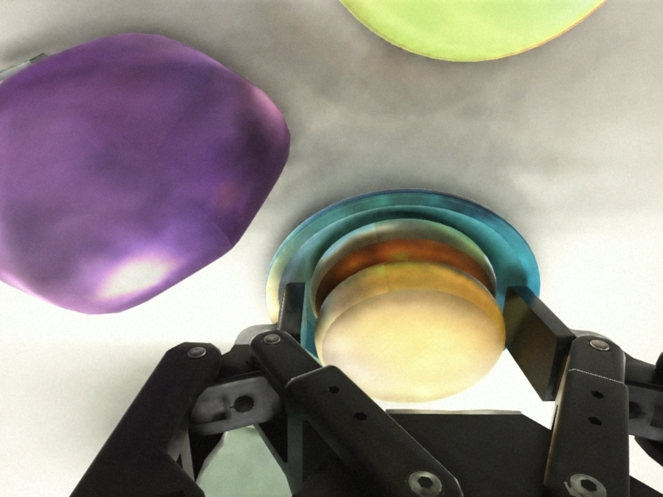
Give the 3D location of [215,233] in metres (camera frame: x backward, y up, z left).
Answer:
(-0.103, 0.003, 0.026)

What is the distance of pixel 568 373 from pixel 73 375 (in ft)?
0.714

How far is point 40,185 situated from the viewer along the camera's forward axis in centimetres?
8.9

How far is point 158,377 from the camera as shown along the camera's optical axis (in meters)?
0.102

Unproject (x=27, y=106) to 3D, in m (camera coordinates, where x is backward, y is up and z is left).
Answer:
(-0.094, 0.030, 0.063)

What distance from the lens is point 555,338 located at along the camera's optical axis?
129mm

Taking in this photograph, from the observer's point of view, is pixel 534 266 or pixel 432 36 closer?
pixel 432 36

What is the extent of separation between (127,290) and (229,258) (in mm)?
76

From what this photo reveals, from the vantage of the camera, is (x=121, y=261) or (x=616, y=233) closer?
(x=121, y=261)

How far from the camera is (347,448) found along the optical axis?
0.080 meters

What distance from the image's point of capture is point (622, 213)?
164 mm

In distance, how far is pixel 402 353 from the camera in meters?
0.150

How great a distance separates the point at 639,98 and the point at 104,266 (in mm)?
154

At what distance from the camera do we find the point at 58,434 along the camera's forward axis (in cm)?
25.5

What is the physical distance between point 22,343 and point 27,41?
0.140 meters

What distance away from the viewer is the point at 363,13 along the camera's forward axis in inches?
3.85

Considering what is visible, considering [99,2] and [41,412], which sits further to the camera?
[41,412]
